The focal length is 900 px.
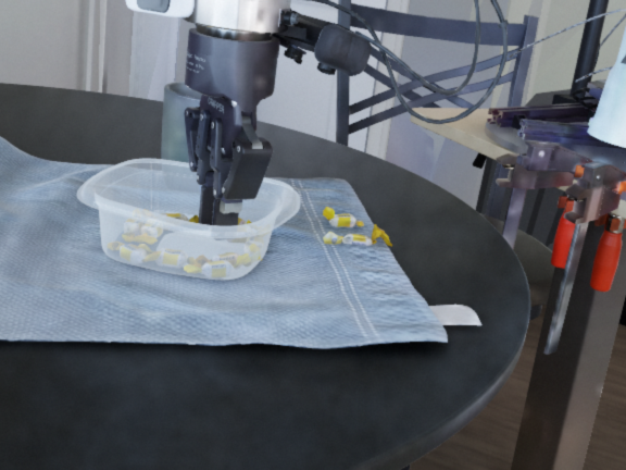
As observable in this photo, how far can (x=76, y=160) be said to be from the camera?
1007mm

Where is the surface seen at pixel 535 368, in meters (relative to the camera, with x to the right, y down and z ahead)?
(0.314, 0.188, 1.272)

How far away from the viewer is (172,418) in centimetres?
53.0

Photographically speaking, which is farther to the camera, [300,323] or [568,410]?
[568,410]

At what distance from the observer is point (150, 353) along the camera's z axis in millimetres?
602

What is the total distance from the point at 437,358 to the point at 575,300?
60.6 centimetres

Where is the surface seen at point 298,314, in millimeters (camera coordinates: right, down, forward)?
(-11, 59, 664)

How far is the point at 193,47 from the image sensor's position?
72.6 centimetres

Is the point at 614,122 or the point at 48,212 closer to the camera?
the point at 48,212

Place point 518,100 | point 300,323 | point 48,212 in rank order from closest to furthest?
point 300,323 < point 48,212 < point 518,100

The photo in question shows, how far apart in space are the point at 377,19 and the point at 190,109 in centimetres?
120.5

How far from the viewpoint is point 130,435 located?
0.51 meters

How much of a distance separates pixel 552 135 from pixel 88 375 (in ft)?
2.74

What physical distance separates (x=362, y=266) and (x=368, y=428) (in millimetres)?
265

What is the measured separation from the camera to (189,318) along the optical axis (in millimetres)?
645

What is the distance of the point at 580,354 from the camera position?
1.19 meters

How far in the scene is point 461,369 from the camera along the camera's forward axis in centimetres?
63.6
